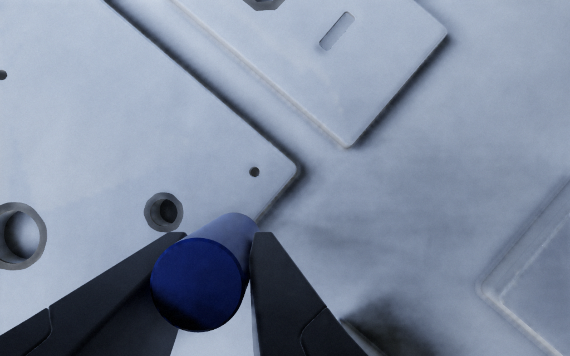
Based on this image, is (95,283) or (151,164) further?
(151,164)

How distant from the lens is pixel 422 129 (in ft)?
0.459

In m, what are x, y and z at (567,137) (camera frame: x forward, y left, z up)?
(0.140, -0.096, 0.014)

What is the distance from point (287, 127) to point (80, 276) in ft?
0.273

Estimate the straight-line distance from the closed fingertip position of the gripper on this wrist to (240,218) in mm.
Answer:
14

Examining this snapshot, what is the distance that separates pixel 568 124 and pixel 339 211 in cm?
8.4

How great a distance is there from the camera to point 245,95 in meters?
0.140

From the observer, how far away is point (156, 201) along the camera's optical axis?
132mm

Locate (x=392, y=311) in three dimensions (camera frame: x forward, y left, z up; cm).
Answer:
(14.0, -3.7, -4.6)

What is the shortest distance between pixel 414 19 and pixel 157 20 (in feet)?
0.282

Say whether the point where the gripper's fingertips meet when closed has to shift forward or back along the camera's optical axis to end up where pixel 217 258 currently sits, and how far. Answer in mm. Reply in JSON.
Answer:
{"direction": "back", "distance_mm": 27}

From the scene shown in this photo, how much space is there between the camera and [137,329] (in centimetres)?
6.7

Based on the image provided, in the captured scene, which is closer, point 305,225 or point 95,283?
point 95,283

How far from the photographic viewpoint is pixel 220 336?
0.140m

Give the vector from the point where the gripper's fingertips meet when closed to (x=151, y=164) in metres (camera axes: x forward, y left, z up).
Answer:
(0.036, 0.027, 0.022)

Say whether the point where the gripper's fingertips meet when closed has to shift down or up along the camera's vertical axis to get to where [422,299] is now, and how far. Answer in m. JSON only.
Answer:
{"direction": "down", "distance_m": 0.024}

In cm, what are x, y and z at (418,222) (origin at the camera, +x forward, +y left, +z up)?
(14.0, -4.6, -1.5)

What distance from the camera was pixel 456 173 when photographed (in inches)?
5.50

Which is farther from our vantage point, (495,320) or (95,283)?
(495,320)

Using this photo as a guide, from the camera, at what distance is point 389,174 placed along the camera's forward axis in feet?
0.459

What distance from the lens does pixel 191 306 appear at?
0.225 ft

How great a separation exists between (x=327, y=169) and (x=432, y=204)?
3.8cm

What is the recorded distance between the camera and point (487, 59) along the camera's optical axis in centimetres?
14.0

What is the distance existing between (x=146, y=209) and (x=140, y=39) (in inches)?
2.16

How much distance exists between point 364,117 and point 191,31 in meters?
0.066
